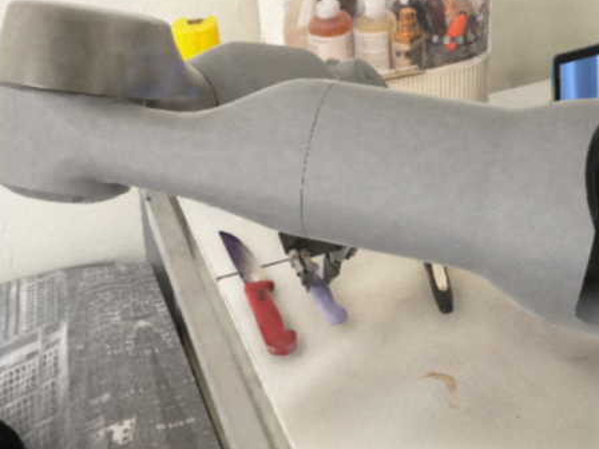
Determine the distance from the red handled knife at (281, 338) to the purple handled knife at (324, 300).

about 2.7 inches

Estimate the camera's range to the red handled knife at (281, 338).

about 42.6 inches

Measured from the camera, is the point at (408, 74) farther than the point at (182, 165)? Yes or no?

yes

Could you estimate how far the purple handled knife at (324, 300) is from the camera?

about 43.8 inches

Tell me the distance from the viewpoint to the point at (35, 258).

about 57.3 inches

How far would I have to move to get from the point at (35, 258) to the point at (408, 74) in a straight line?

about 24.3 inches

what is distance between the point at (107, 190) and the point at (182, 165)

about 2.6 inches

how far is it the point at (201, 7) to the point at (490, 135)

about 35.9 inches

